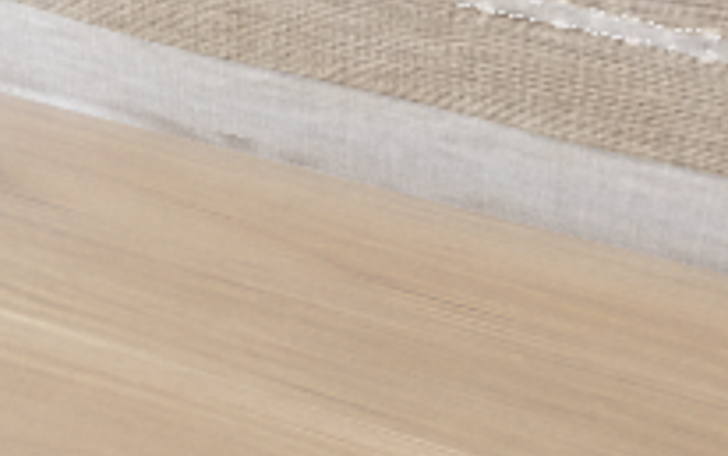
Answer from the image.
> dist point 54,422 to point 164,86? [millimetres] Answer in JSON.
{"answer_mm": 239}
> Estimate depth: point 54,422. [millimetres] Answer in JSON.
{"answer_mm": 440}
> depth from camera for point 295,454
[millimetres] Answer in JSON.
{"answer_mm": 429}
> i need the depth for point 164,86
[millimetres] Answer in JSON.
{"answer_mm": 642}
